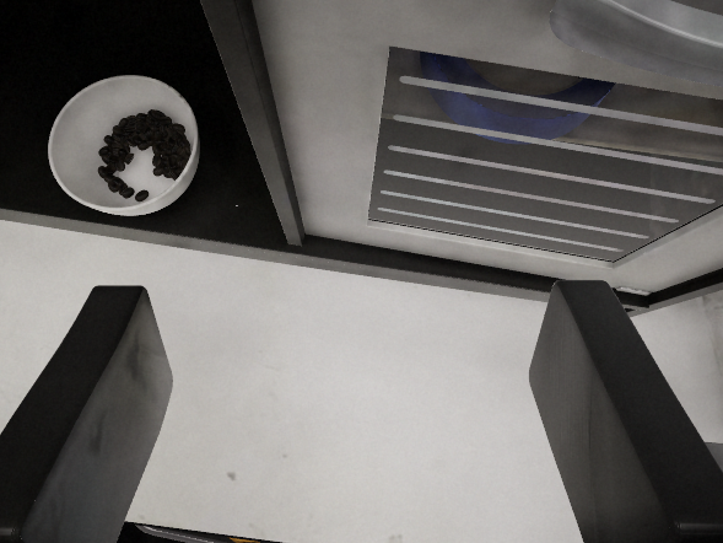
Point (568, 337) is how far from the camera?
7.2 centimetres
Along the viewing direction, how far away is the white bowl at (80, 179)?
43.3 centimetres
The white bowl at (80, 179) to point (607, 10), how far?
42.0 centimetres
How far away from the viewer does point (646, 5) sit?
13.1 centimetres
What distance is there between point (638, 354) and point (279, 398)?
45.8 centimetres
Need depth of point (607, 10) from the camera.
13.2 centimetres
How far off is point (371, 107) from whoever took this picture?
24.1 centimetres
